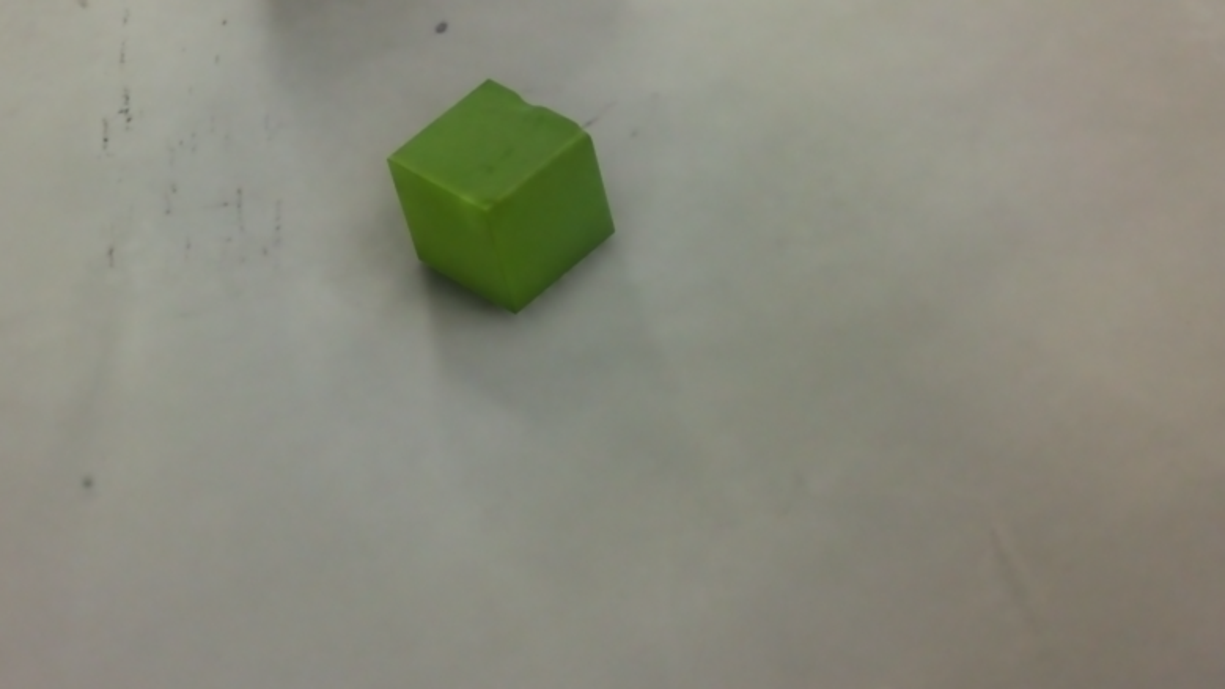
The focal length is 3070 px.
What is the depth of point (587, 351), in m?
0.701
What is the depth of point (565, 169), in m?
0.706
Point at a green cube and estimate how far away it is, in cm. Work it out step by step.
Location: (497, 213)
Endpoints: (438, 117), (566, 272)
Apparent size = sqrt((566 - 438)^2 + (272 - 117)^2) = 201 px
Actual size: about 4.7 cm
Depth = focal length * actual size / apparent size = 3070 * 4.7 / 201 = 71.8 cm
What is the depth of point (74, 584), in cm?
68.3
